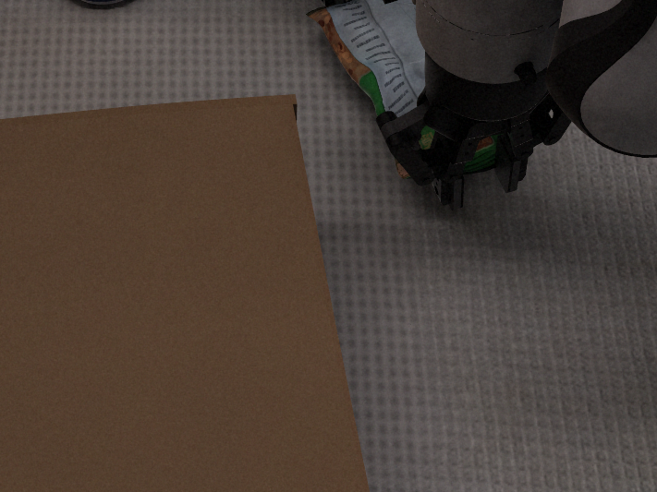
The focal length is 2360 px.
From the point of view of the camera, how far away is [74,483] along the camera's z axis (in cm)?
120.6

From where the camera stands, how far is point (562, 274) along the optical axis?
1485 millimetres

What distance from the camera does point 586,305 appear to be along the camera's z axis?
146.7cm

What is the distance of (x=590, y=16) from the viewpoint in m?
1.184

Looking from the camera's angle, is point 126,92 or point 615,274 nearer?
point 615,274

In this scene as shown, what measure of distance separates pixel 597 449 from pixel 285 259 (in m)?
0.222

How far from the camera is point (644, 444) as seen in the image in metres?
1.387

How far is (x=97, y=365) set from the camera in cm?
126.4

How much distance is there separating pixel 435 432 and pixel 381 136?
0.856ft

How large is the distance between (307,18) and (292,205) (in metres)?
0.340

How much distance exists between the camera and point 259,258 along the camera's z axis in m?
1.323

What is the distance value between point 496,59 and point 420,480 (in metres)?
0.249

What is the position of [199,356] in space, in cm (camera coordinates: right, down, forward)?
(-7.0, 6.0, 126.9)

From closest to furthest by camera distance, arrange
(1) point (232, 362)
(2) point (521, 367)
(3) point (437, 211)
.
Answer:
(1) point (232, 362) → (2) point (521, 367) → (3) point (437, 211)

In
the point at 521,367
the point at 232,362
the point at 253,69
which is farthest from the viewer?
the point at 253,69

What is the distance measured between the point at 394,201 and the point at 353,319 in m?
0.109

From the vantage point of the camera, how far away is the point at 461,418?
55.14 inches

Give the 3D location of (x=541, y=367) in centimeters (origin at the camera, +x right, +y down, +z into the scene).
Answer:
(12.8, 7.4, 142.9)

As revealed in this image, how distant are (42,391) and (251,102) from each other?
0.256 metres

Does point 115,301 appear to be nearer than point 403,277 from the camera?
Yes

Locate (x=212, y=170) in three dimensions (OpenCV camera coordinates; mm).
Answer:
(-68, -44, 1373)

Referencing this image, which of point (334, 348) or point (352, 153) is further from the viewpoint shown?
point (352, 153)

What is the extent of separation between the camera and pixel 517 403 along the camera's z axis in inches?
55.47
